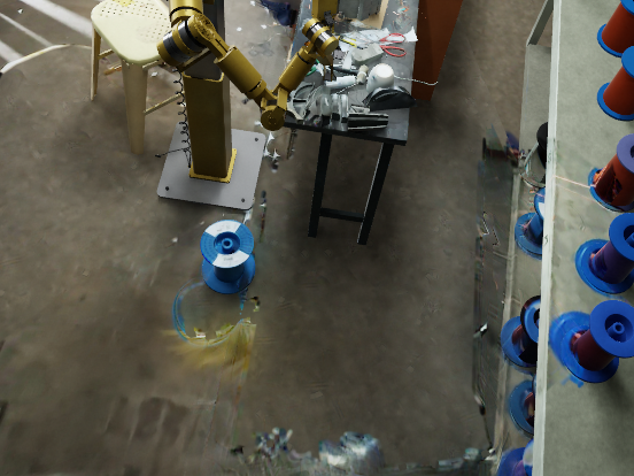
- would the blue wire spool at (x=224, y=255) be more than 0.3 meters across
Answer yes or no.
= No.
